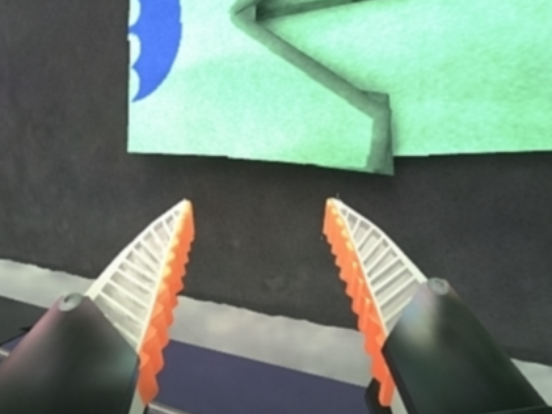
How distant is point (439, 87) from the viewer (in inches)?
5.04

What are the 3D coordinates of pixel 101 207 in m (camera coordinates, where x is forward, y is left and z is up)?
(0.210, 0.131, 0.003)

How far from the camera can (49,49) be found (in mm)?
206

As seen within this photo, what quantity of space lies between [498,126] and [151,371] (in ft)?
0.49

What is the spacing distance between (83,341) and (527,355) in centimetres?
17.4

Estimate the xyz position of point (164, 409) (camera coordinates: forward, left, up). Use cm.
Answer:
(15.9, 5.8, -9.9)

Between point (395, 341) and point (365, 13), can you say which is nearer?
point (395, 341)

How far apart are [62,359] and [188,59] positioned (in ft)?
0.49

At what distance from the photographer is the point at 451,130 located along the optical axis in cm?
13.0

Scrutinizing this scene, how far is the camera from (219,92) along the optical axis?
0.15m

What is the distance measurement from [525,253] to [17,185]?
0.35 meters

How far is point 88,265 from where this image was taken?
0.725 ft

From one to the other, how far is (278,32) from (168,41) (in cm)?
6.5

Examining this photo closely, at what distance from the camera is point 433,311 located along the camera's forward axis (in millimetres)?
66

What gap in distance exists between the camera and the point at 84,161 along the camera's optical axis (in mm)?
209

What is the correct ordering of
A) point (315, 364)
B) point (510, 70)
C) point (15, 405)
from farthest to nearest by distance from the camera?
point (315, 364), point (510, 70), point (15, 405)

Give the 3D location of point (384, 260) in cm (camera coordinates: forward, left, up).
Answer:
(8.4, -2.9, -1.2)

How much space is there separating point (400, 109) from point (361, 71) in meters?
0.03

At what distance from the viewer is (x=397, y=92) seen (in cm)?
13.3

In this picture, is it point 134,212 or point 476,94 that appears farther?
point 134,212

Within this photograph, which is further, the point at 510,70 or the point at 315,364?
the point at 315,364

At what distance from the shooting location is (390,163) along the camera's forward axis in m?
0.14

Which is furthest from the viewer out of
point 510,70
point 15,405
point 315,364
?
point 315,364
